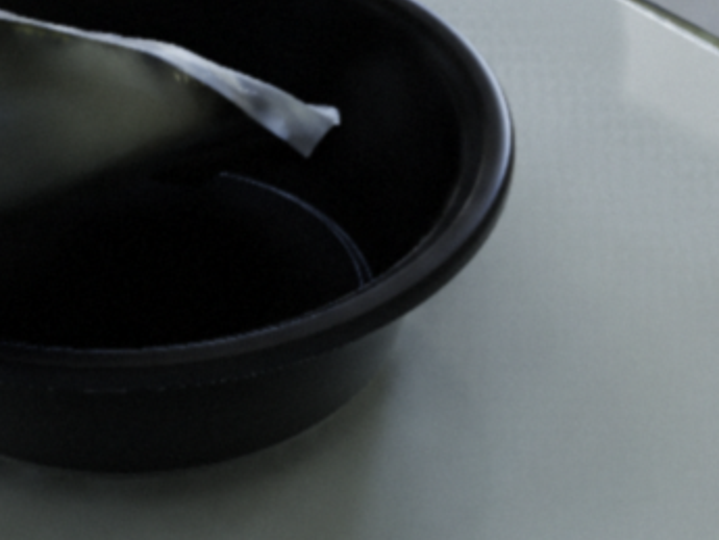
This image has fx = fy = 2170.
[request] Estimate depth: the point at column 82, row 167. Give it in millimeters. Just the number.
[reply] 447
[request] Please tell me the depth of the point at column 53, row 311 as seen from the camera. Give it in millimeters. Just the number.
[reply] 534
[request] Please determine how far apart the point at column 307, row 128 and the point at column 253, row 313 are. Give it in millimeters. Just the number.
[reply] 63
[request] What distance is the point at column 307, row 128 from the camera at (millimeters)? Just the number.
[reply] 490
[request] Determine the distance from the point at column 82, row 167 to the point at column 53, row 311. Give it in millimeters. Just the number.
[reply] 94
